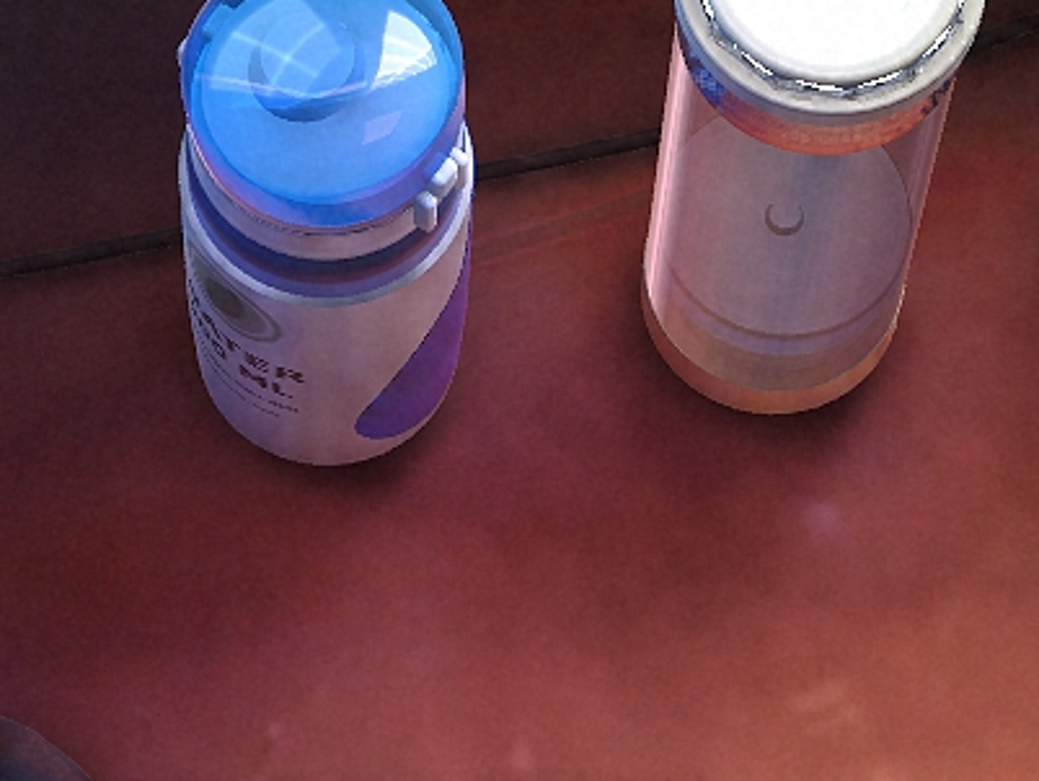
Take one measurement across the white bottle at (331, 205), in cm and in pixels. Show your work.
Physical size ≈ 7.0 cm
Edges: (180, 205), (472, 205)
Apparent size = 472 - 180 = 292 px
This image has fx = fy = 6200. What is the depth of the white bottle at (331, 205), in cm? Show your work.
Distance = focal length · physical size / apparent size = 6200 · 7.0 / 292 = 148.6 cm
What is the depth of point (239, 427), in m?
1.606
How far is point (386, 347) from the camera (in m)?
1.527
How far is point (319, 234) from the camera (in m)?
1.453
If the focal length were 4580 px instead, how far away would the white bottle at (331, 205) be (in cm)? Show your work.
Distance = focal length · physical size / apparent size = 4580 · 7.0 / 292 = 109.8 cm
